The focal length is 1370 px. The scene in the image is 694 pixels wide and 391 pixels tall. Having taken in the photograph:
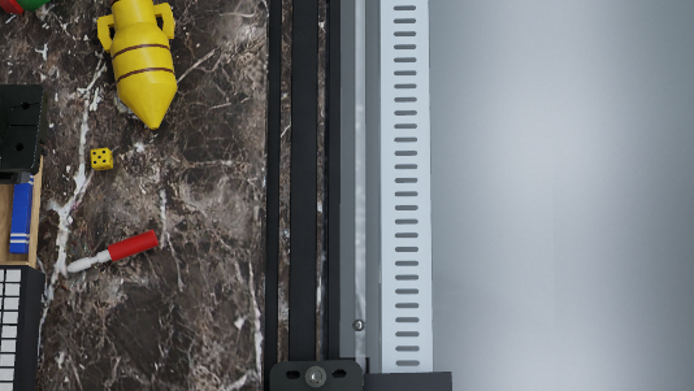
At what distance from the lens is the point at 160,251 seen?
1.087 metres

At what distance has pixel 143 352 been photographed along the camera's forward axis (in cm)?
107.2

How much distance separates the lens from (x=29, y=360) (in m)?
1.045

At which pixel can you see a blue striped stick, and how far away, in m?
(21, 227), 1.058 m

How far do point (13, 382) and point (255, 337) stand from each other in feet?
0.609

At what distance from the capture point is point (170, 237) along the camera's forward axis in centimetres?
108.9

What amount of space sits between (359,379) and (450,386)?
69 millimetres

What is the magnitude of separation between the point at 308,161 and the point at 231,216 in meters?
0.075

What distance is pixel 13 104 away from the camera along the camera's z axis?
953 millimetres

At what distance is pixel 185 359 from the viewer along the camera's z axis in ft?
3.509

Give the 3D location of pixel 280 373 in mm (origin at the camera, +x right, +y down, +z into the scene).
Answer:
(-50, 134, 1036)

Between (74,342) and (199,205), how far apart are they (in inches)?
5.70

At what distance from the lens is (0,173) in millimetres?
956

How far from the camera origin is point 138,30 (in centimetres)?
107.6

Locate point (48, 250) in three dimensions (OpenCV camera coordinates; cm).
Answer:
(-23.8, 4.4, 109.2)
